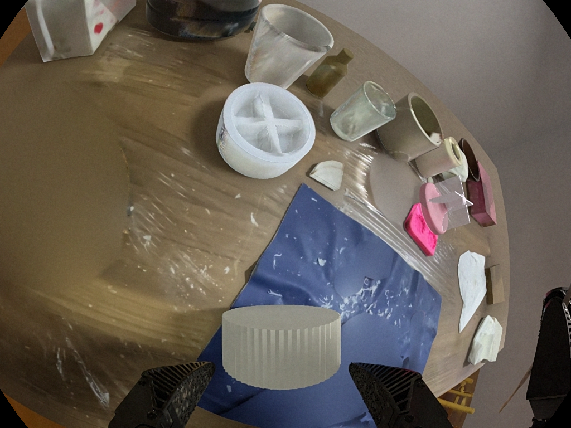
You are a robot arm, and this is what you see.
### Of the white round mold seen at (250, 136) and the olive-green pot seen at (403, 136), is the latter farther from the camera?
Yep.

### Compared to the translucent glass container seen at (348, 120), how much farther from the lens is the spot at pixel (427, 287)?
Around 5.4 cm.

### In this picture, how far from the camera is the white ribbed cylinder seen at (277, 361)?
Around 11.2 cm.

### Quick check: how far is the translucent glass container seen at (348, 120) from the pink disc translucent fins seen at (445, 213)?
Around 22.9 cm.

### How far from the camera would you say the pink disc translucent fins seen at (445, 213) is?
Around 32.0 cm.

